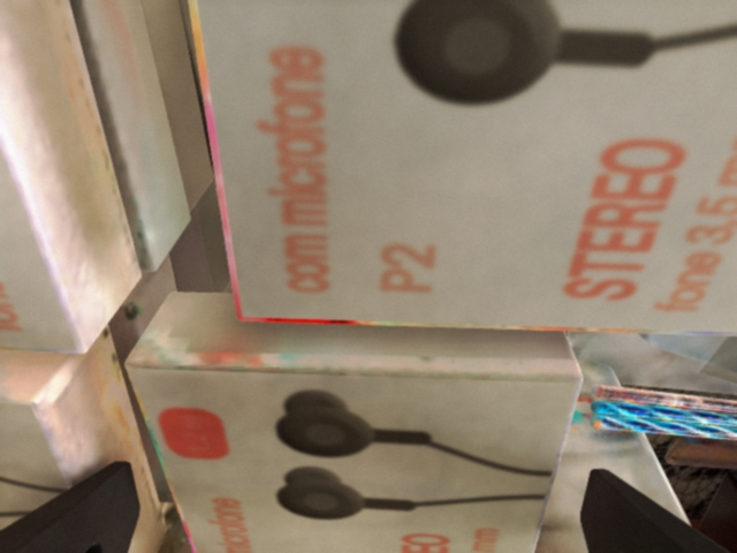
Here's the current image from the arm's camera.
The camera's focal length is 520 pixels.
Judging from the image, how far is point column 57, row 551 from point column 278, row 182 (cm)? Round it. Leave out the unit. 7
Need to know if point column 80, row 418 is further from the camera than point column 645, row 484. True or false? false
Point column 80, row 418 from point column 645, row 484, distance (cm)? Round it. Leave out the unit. 15
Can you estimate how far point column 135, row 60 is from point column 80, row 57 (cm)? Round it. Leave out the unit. 2
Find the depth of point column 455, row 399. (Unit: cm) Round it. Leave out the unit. 9
